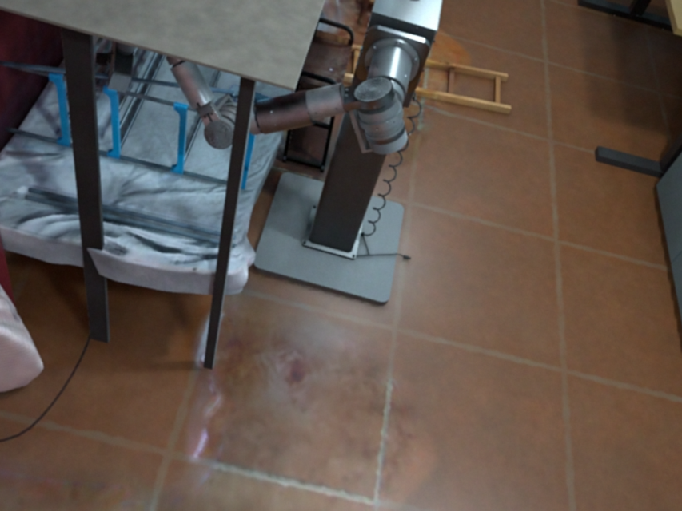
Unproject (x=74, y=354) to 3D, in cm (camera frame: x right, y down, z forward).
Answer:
(-79.7, 29.8, 223.7)

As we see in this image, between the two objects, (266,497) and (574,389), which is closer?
(266,497)

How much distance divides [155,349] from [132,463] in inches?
14.61

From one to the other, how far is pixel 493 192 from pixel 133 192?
156.2 centimetres

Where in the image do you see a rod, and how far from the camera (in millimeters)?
(204,231), 2038 millimeters

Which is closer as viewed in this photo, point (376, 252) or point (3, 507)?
point (3, 507)

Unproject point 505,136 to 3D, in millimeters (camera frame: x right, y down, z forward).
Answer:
(728, -525, 3329)

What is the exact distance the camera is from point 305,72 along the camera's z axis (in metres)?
2.605

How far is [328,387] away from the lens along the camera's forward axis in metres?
2.354

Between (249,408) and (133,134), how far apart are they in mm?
889

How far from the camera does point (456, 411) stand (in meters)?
2.401

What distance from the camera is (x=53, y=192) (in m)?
2.031

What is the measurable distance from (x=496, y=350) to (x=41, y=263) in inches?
60.71

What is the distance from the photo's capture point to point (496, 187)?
310.9 cm

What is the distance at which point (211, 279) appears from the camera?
1988 mm

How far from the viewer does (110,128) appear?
222.6 cm

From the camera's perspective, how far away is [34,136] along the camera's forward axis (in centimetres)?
212.8

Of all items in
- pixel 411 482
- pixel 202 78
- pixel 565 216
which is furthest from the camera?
pixel 565 216
